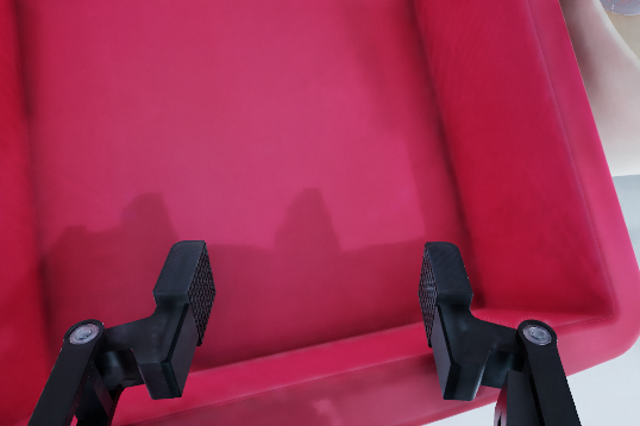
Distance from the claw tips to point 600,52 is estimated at 9.9 cm.
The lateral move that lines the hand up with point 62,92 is 9.6 cm to the left.
